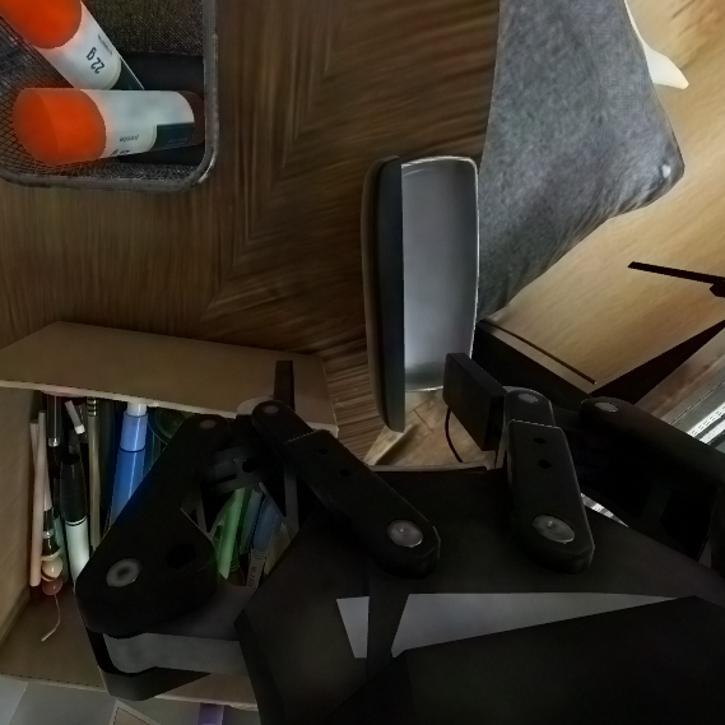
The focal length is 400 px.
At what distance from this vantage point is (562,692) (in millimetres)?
38

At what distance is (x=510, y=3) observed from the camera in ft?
2.169

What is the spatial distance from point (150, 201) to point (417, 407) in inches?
51.03

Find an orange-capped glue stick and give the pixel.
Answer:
[91, 64]

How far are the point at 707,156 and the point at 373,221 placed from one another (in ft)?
5.189

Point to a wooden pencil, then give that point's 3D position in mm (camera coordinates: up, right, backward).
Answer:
(40, 497), at (-94, -236, -241)

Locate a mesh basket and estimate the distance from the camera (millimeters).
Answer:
[153, 75], 209 millimeters

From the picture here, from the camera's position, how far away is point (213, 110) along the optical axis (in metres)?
0.141

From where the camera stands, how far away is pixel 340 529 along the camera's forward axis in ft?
0.267

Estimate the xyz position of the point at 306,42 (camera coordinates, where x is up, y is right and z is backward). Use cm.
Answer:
(19.8, -4.3, -22.7)

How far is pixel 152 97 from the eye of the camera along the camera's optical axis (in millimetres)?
177

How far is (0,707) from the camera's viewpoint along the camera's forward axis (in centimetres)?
92.1

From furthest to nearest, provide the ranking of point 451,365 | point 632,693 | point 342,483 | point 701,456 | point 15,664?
point 15,664
point 451,365
point 701,456
point 342,483
point 632,693

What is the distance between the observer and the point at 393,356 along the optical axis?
22.9cm

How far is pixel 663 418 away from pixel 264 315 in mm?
604

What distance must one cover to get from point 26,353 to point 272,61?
231 mm

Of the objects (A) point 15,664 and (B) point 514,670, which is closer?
(B) point 514,670

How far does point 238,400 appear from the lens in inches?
8.19

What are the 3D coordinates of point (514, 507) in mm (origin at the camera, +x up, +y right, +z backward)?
(-26, 24, -84)

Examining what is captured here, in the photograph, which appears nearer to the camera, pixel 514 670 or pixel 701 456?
pixel 514 670
